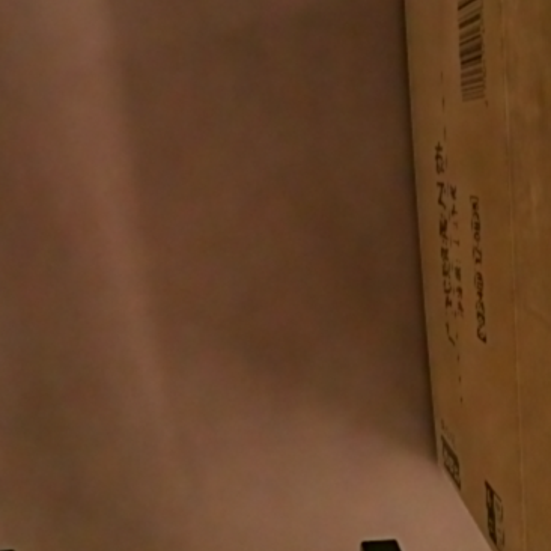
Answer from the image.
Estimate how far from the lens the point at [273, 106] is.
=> 56.2 centimeters
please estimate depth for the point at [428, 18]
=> 49.1 centimeters
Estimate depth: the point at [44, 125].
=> 55.8 centimeters
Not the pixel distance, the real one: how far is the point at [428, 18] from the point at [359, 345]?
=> 22.5 centimeters
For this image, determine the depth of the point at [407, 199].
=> 57.5 centimeters
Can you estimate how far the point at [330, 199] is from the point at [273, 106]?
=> 7.4 centimeters
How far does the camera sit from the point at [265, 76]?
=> 55.9 centimeters
